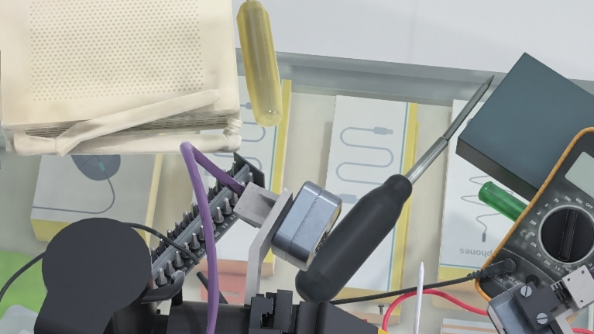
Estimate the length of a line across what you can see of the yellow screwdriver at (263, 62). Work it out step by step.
Actual span ≈ 2.3 cm
Endpoints: (244, 66), (276, 60)
Span in pixels = sqrt((276 - 244)^2 + (66 - 60)^2) = 33 px
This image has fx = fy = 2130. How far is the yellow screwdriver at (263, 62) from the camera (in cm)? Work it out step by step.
Depth = focal length * actual span / span in pixels = 2130 * 2.3 / 33 = 148.5 cm
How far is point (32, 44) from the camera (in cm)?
150.9
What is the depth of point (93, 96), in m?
1.495
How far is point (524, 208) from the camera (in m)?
1.492
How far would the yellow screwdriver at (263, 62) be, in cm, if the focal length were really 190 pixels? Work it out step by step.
Depth = focal length * actual span / span in pixels = 190 * 2.3 / 33 = 13.2 cm
